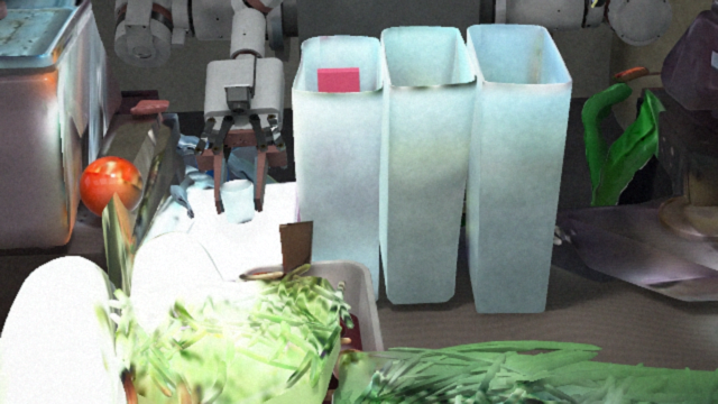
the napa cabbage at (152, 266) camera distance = 772 mm
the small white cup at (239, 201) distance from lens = 926 mm
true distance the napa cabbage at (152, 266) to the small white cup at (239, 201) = 171 mm
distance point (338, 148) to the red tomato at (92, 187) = 242 mm
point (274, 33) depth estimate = 1383 mm
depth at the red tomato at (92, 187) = 882 mm
